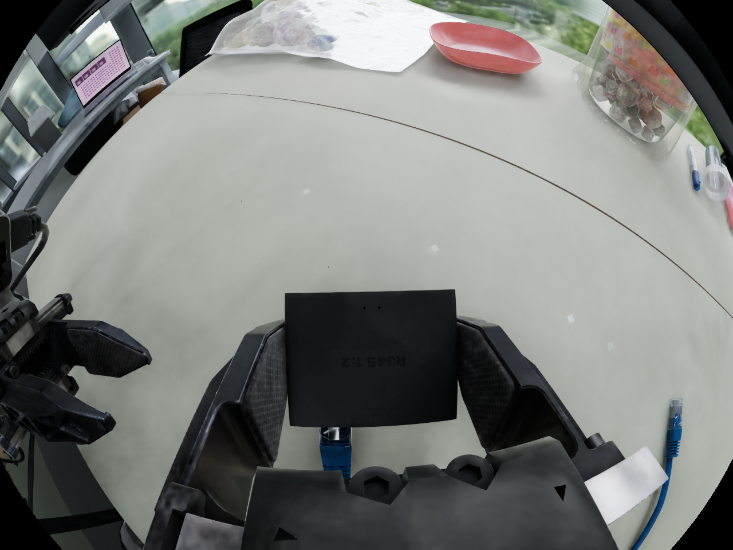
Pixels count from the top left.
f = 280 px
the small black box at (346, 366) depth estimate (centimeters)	8.5
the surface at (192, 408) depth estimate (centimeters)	13.3
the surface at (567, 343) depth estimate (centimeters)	13.1
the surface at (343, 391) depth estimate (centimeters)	8.4
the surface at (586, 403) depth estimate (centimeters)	11.5
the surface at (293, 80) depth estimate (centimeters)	27.2
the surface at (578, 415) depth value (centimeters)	11.3
